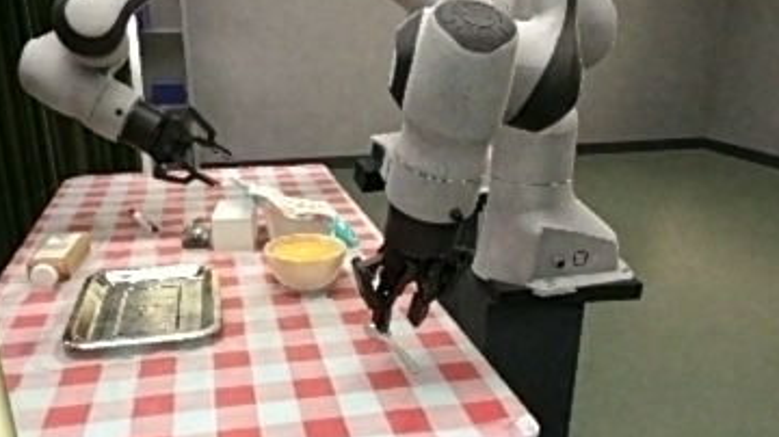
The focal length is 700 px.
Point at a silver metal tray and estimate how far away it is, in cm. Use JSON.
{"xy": [169, 314], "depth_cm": 90.2}
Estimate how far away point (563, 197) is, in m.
0.929
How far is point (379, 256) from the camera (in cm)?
70.1
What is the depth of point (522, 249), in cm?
93.4
